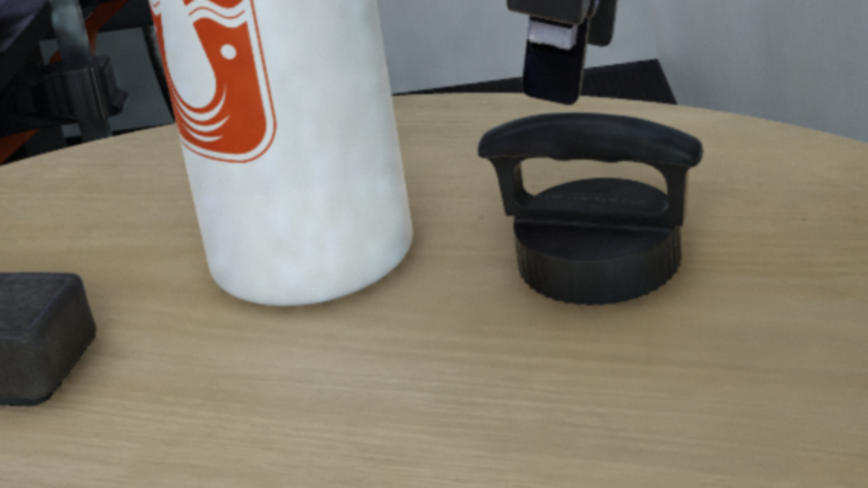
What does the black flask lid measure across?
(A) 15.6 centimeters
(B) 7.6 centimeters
(B) 7.6 centimeters
